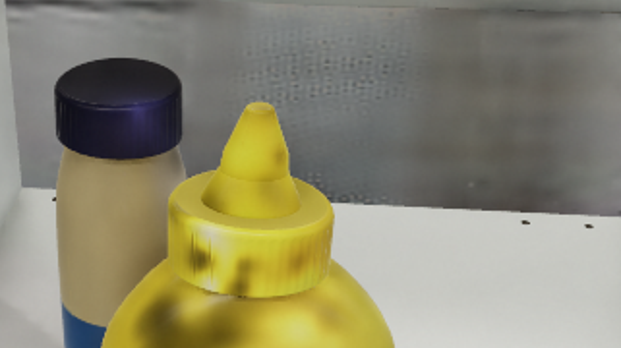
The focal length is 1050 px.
Input: What distance separates pixel (335, 343) from the camera?
[A] 55cm
[B] 26cm
Output: B
Input: Compute the norm of the vector from pixel (463, 215) to pixel (376, 287).
[A] 16cm
[B] 9cm
Output: B
Input: Is pixel (376, 287) out past 30cm from the camera?
[A] No
[B] Yes
Output: B
Input: Tell me how far into the scene pixel (463, 215) sits, measured from the camera.
[A] 58cm
[B] 28cm
Output: A
